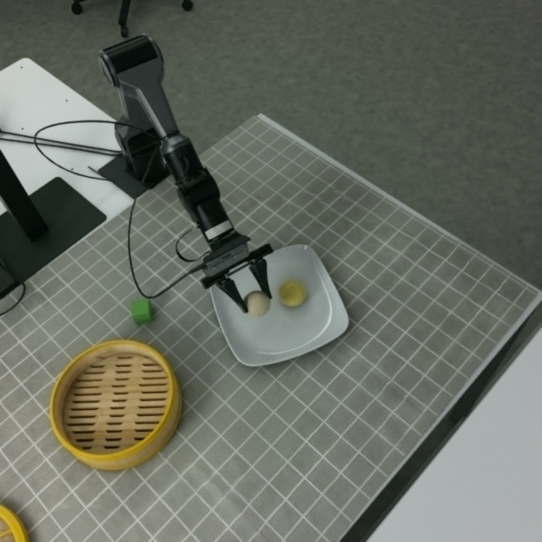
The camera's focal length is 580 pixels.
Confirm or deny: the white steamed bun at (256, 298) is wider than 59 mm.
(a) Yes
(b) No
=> (b) No
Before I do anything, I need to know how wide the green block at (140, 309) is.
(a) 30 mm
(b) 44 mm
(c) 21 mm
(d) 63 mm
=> (b) 44 mm
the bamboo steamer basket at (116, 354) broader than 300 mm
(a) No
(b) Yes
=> (a) No
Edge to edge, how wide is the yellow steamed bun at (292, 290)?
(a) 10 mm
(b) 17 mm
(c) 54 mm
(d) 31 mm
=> (c) 54 mm
